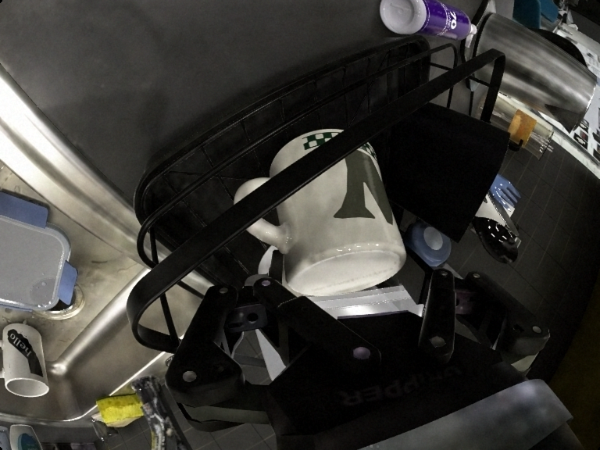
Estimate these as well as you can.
Of the two candidates, the cutlery holder near <455, 151> and the silver electric kettle near <537, 83>, the one nearest the TCP is the cutlery holder.
